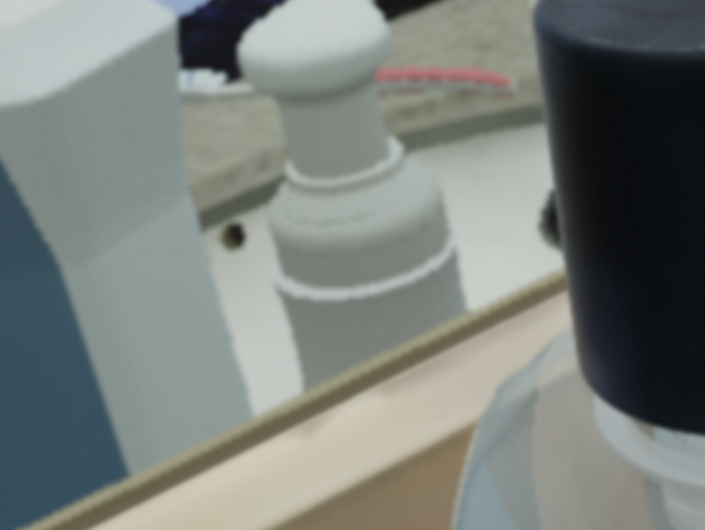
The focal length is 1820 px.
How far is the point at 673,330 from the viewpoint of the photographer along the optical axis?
0.582ft

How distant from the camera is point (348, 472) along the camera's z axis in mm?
354

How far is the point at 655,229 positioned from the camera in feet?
0.57

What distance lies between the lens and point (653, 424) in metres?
0.18

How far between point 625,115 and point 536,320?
0.21m

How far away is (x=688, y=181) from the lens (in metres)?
0.17

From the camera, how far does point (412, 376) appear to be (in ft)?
1.20

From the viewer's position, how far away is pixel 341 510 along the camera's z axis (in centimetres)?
35.4

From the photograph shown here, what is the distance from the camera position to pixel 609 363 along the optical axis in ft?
0.61

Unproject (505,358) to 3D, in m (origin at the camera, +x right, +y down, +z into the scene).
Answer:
(0.031, 0.019, 0.372)

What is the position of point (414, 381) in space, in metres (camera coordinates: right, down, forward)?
(0.012, 0.023, 0.366)

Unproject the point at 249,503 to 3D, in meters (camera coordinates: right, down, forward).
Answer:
(-0.020, 0.045, 0.348)

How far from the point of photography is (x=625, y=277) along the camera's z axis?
7.03 inches
